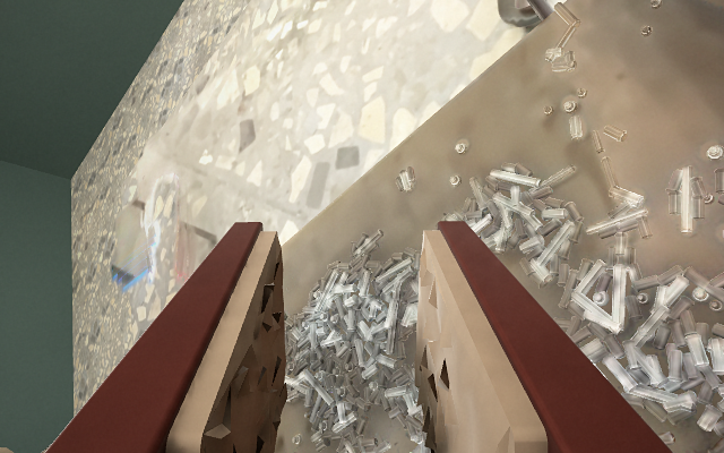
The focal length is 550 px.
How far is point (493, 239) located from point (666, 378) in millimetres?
66

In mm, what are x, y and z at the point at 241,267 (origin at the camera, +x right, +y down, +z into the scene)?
(-12, 4, 55)

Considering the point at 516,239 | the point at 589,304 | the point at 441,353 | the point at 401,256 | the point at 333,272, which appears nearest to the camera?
the point at 441,353

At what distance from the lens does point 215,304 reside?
0.152 ft

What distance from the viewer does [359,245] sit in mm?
235

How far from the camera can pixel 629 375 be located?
0.483ft

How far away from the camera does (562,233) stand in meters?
0.170

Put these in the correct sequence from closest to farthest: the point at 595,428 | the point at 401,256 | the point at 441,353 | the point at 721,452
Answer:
the point at 595,428 < the point at 441,353 < the point at 721,452 < the point at 401,256

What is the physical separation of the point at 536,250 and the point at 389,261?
0.063 meters

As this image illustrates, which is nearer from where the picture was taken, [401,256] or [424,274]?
[424,274]

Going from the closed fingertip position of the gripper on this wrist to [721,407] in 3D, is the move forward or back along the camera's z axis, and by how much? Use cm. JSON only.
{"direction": "forward", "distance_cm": 5.9}

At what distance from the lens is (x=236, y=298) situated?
0.049m

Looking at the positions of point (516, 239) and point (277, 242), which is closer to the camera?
point (277, 242)

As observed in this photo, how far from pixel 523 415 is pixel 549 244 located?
0.148 meters

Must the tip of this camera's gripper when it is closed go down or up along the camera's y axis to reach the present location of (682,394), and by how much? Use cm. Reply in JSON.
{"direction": "down", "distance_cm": 3.1}

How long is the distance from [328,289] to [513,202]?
9.2 centimetres

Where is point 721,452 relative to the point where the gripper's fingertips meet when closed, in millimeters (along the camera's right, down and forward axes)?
(86, 43, 59)

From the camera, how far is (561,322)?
165 mm

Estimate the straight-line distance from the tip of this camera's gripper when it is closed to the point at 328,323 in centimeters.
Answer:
16.7

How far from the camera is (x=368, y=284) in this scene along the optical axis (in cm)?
22.2

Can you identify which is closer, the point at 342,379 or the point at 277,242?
the point at 277,242

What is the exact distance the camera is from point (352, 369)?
22.0 cm

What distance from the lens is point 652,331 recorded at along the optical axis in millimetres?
145

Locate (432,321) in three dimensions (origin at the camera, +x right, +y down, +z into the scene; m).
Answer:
(0.008, 0.010, 0.060)

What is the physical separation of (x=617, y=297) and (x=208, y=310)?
0.449 ft

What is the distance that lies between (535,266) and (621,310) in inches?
1.17

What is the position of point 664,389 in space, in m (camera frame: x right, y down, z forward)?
(0.078, 0.042, 0.142)
